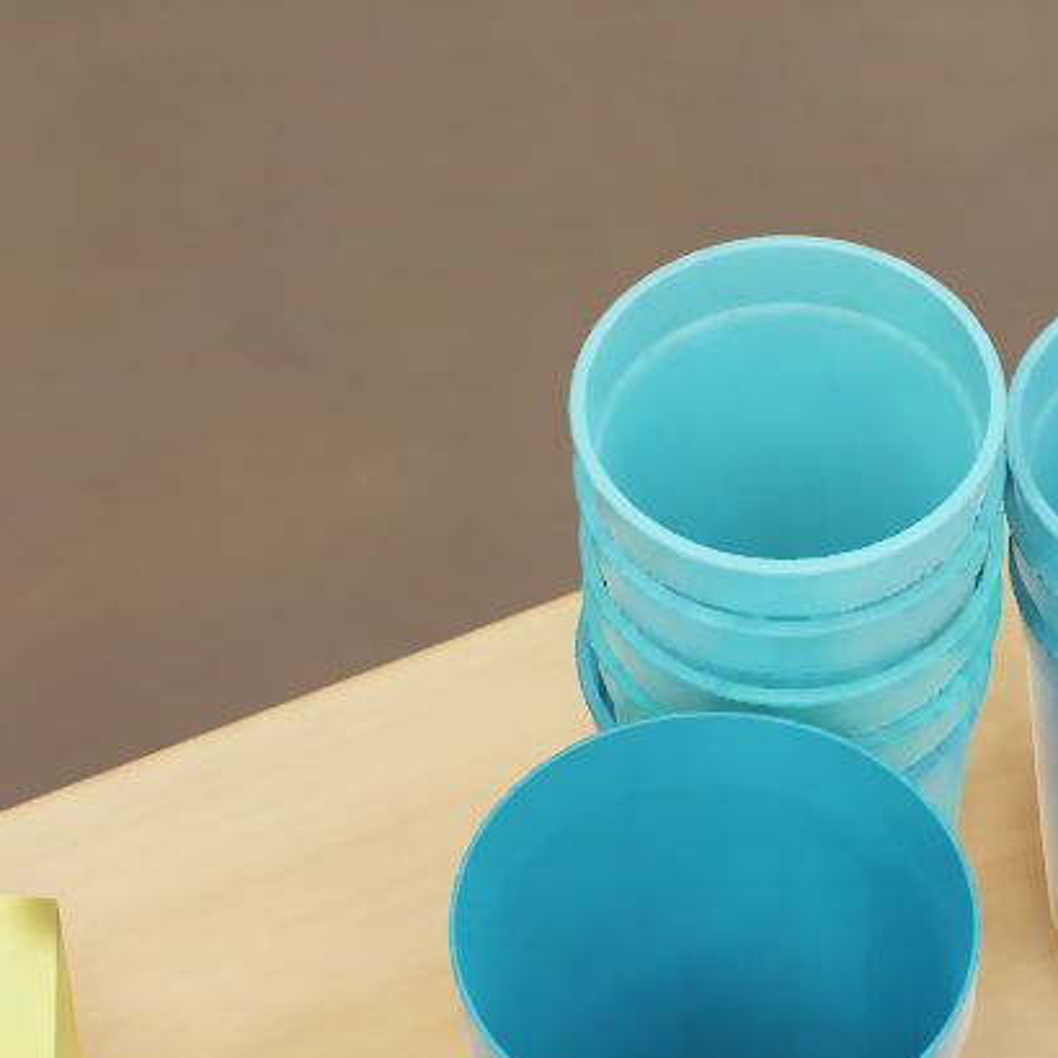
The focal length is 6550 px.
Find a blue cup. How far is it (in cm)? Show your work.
Location: (814, 486)
Opposite edges: (570, 428), (1003, 428)
Span in the image = 1003 - 570 = 433 px
Physical span ≈ 7.5 cm
Depth = focal length × physical span / span in the image = 6550 × 7.5 / 433 = 113.5 cm
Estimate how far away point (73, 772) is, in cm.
253.2
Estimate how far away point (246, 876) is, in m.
1.31
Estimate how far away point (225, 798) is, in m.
1.32
